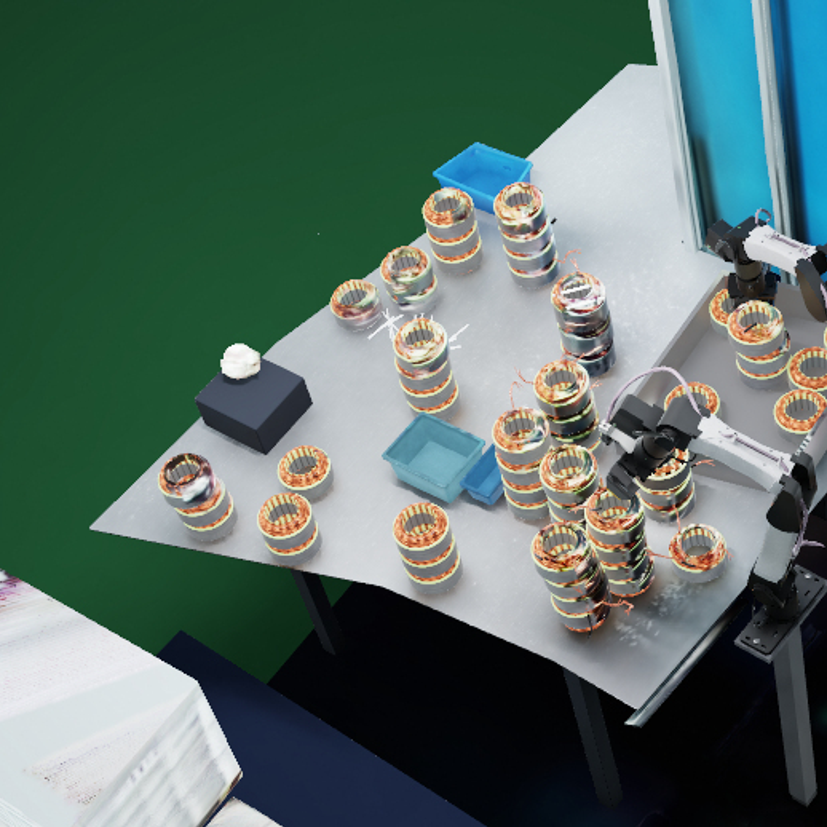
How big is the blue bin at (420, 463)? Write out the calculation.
Real size ≈ 16.9 cm
Edges: (397, 437), (467, 472)
Size in the image = sqrt((467 - 397)^2 + (472 - 437)^2) = 78 px
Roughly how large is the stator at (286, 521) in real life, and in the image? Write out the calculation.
Real size ≈ 11.6 cm
Edges: (273, 495), (298, 545)
Size in the image = sqrt((298 - 273)^2 + (545 - 495)^2) = 56 px
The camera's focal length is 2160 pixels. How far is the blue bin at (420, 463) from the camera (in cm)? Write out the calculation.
Distance from the camera = focal length * real size / size in the image = 2160 * 16.9 / 78 = 468.0 cm
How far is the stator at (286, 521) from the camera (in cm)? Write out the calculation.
Distance from the camera = focal length * real size / size in the image = 2160 * 11.6 / 56 = 447.4 cm
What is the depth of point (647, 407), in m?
3.818
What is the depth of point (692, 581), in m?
4.221
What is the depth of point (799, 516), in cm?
377.9
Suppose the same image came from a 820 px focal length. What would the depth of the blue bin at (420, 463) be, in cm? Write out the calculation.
Distance from the camera = focal length * real size / size in the image = 820 * 16.9 / 78 = 177.7 cm
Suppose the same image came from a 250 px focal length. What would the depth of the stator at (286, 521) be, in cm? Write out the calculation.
Distance from the camera = focal length * real size / size in the image = 250 * 11.6 / 56 = 51.8 cm
